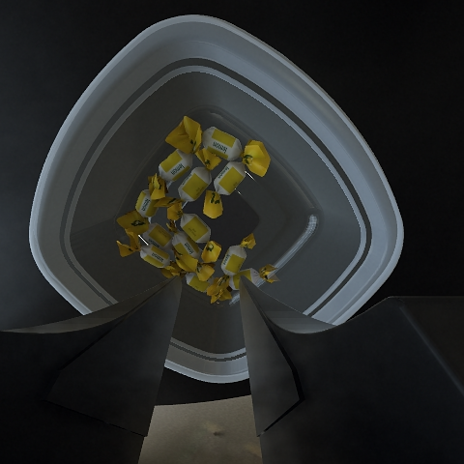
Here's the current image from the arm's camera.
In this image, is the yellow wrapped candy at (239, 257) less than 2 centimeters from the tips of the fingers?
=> No
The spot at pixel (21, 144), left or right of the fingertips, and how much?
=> 14.2 centimeters left
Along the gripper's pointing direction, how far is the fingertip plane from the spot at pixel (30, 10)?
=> 10.8 centimeters
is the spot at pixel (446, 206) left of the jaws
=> No
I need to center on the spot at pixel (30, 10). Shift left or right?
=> Left
